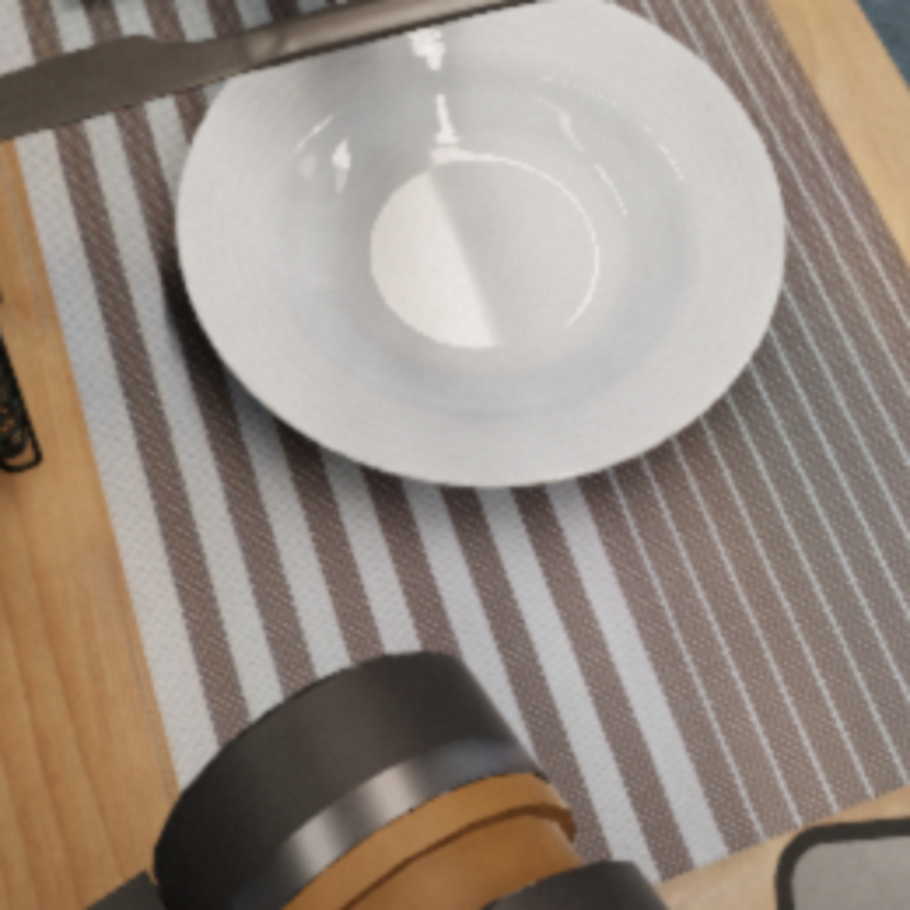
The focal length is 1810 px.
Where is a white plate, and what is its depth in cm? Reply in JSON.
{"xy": [481, 159], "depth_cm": 67.7}
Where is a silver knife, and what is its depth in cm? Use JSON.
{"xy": [8, 106], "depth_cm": 42.2}
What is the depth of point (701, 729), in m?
0.575
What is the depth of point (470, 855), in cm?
22.7
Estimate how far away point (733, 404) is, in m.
0.641
